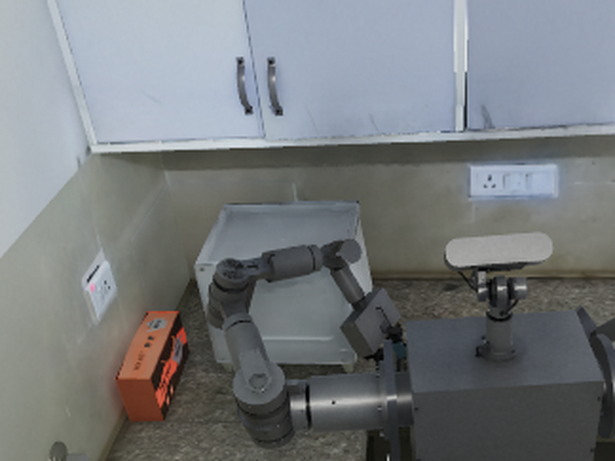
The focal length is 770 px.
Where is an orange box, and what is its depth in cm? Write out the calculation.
Pixel: (156, 331)
Edges: (132, 421), (172, 311)
Size in the image = √((172 - 132)² + (421 - 311)²) = 117 px
Real size ≈ 29.7 cm
Distance from the camera = focal length · real size / size in the image = 770 · 29.7 / 117 = 195.5 cm
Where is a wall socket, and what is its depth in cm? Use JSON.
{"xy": [99, 289], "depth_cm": 170.2}
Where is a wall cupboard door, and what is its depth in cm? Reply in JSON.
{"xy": [319, 4], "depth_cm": 144.9}
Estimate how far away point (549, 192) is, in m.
2.01
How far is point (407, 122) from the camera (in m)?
1.57
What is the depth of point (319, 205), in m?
1.97
